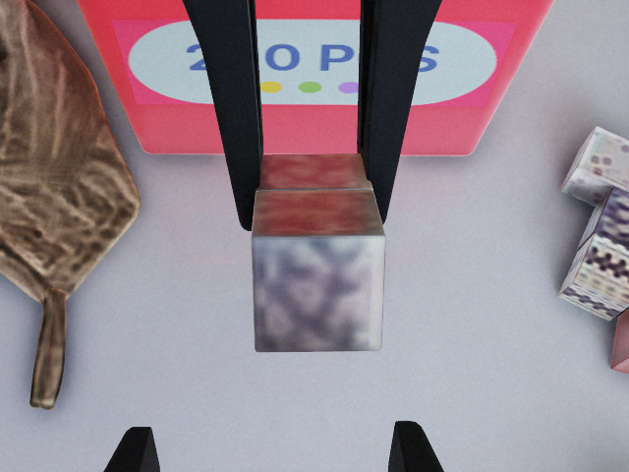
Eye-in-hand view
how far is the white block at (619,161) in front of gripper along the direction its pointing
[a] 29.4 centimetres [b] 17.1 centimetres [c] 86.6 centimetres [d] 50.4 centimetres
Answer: [b] 17.1 centimetres
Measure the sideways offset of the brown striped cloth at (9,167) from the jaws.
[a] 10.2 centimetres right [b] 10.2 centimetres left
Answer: [b] 10.2 centimetres left
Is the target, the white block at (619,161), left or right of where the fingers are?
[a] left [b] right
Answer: [b] right
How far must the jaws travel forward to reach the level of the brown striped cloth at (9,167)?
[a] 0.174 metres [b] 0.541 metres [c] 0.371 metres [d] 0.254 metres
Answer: [a] 0.174 metres
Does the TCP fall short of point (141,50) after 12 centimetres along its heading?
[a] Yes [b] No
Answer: [a] Yes
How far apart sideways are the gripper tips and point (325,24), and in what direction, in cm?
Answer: 1.3 centimetres right
